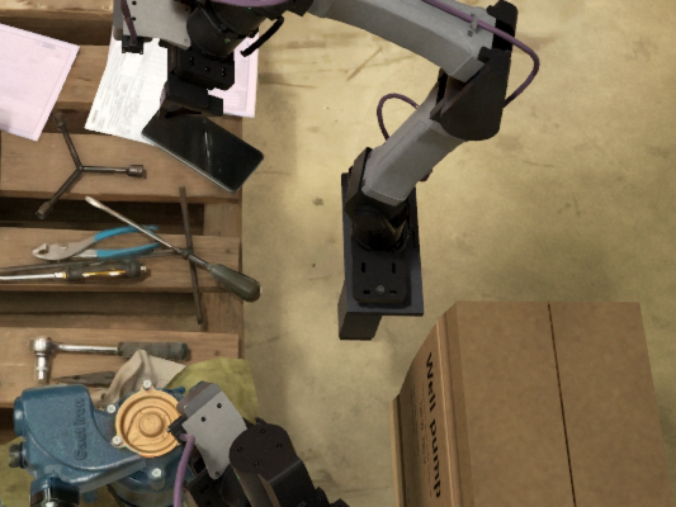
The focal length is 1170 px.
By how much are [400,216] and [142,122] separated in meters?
0.41

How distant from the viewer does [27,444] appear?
4.043 feet

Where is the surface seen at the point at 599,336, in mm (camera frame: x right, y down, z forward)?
(325, 103, 1450)

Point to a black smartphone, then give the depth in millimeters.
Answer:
(223, 169), 1612 millimeters

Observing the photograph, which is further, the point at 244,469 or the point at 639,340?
the point at 639,340

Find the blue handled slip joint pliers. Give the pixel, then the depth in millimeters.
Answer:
(58, 250), 1532 millimeters

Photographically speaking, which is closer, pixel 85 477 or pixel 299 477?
pixel 299 477

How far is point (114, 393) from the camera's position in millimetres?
1418

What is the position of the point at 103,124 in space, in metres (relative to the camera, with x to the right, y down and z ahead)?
(-0.328, -0.180, 1.631)

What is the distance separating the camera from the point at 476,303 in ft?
4.76

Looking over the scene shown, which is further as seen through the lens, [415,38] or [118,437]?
[118,437]

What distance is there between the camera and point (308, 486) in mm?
1027

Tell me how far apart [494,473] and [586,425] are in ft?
0.43

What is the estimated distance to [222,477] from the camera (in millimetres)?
1122

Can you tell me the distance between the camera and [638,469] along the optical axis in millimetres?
1380

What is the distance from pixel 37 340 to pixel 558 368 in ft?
2.12

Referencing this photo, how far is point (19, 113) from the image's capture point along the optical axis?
1624mm

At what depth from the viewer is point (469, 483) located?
4.450 feet

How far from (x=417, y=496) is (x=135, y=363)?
1.404 ft
